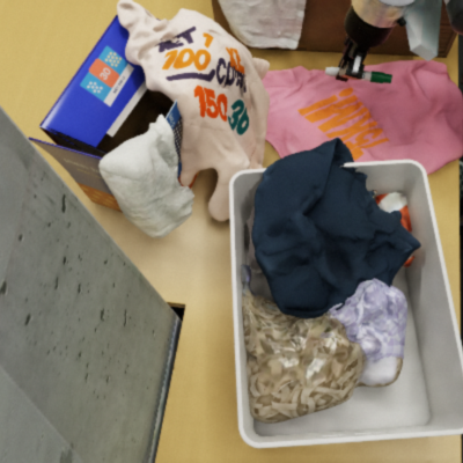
### Jaw opening for the white rag at [125, 174]?
1: 19.0 centimetres
2: 64.9 centimetres
3: 10.3 centimetres
4: 35.1 centimetres
3

### Not the length, the width: how wide is the lavender cloth at [384, 309]?
1: 18.1 centimetres
2: 9.2 centimetres
3: 35.5 centimetres
2

